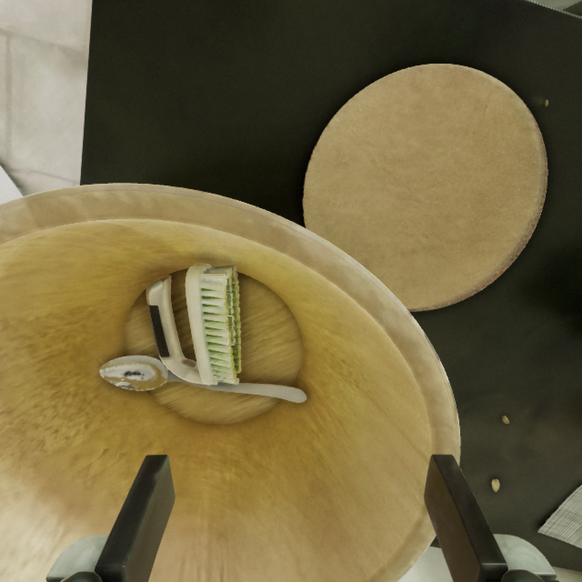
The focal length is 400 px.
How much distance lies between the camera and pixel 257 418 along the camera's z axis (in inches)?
14.33

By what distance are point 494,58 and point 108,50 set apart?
0.265 metres

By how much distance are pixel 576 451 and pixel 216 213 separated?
17.52 inches

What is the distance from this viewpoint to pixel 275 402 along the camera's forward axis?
35.9 cm

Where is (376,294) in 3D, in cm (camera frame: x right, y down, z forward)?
(3.7, 0.1, 17.0)

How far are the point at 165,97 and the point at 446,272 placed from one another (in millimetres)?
250

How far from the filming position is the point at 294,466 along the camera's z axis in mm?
327

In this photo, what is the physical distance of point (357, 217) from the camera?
0.994ft

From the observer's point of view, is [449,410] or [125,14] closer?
[449,410]

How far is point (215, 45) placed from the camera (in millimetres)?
269

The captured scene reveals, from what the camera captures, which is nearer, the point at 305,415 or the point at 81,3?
the point at 305,415

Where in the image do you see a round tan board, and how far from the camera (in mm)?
(372, 185), 294 mm

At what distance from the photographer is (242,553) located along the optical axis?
304 mm

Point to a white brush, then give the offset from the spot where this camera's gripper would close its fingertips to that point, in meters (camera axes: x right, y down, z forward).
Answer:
(216, 364), offset (-0.059, -0.001, 0.157)

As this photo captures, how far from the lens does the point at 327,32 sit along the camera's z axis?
0.266 m

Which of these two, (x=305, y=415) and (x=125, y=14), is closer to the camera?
(x=125, y=14)

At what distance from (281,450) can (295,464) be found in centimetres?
1.8

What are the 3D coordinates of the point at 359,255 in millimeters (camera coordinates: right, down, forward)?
(55, -28, 314)

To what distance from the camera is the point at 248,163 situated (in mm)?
297

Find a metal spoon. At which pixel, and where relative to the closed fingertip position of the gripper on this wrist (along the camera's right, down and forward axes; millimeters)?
(151, 377), offset (-122, 17, 193)
